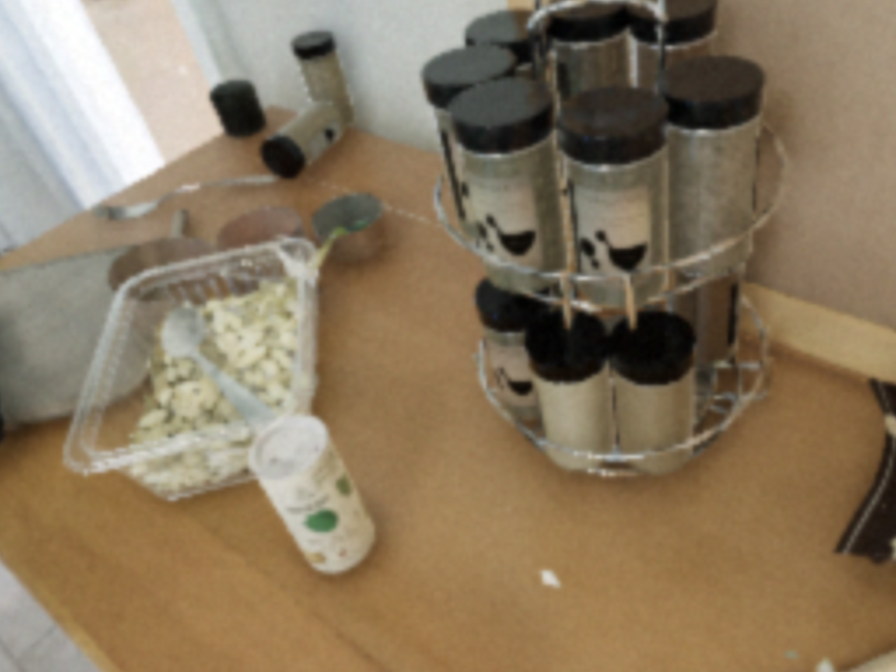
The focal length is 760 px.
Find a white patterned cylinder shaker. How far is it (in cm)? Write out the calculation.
Location: (292, 484)
Edges: (280, 510), (349, 476)
Size in the image = √((349 - 280)² + (510 - 476)²) = 77 px
True size ≈ 3.8 cm
Distance = focal length × true size / size in the image = 760 × 3.8 / 77 = 37.5 cm
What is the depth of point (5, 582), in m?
1.49
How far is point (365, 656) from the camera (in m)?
0.39
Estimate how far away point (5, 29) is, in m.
1.41
